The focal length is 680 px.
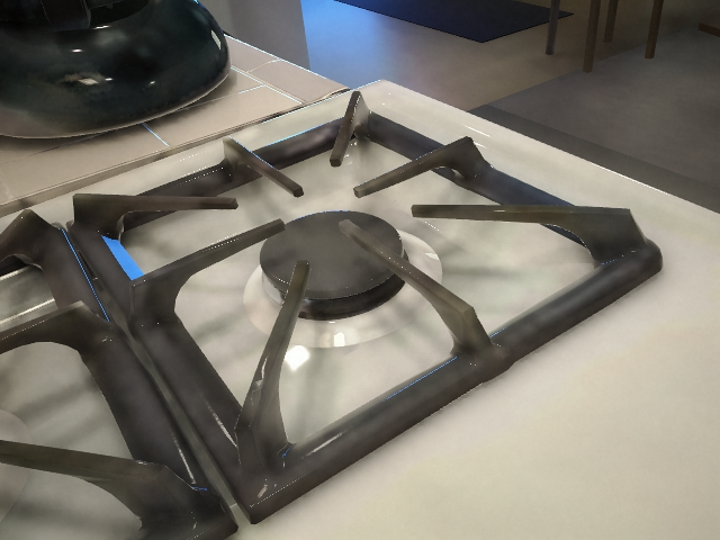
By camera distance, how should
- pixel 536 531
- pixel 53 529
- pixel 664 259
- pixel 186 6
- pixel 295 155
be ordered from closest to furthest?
pixel 536 531, pixel 53 529, pixel 664 259, pixel 295 155, pixel 186 6

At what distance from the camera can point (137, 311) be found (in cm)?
31.9

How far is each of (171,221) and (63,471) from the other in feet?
0.734

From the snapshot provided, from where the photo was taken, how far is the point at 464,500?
0.233 meters

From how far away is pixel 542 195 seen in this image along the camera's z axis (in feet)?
1.229

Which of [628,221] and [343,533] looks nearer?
[343,533]

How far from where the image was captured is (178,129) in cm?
51.4

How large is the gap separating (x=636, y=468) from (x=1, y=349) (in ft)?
0.850

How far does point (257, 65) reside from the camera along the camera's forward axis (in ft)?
2.045

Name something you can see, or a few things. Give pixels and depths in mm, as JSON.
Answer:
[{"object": "burner grate", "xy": [226, 430], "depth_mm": 263}]

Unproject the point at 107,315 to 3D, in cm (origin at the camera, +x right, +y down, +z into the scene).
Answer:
(-12.4, 2.2, 33.4)

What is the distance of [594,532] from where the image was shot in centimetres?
21.8

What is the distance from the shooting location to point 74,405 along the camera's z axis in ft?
1.088

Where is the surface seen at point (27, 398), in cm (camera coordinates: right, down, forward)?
(-16.6, 6.4, 33.9)

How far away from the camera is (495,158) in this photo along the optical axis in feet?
1.419

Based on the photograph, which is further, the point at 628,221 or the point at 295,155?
the point at 295,155

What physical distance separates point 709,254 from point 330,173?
25.1cm

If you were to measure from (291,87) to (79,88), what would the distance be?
6.54 inches
